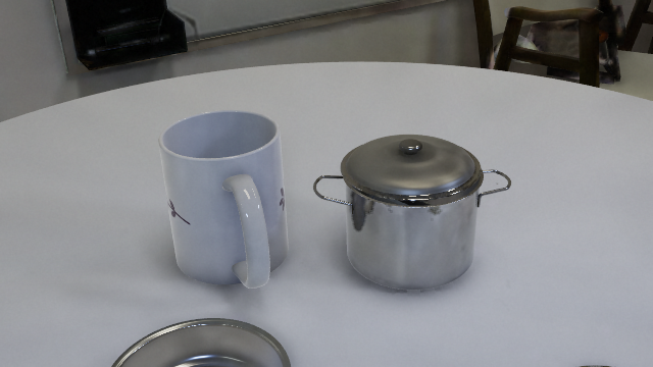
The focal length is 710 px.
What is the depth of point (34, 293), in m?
0.486
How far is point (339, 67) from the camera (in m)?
0.874
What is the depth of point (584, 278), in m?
0.482
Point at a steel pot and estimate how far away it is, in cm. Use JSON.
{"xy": [439, 236], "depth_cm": 45.3}
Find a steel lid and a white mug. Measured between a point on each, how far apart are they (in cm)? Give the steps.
Steel lid: pixel (370, 168), depth: about 46.7 cm
White mug: pixel (207, 229), depth: about 46.6 cm
Difference in the image plane: about 11.5 cm
Depth difference = 46.7 - 46.6 = 0.1 cm
Straight-line distance = sqrt(difference in the image plane^2 + depth difference^2) = sqrt(11.5^2 + 0.1^2) = 11.5 cm
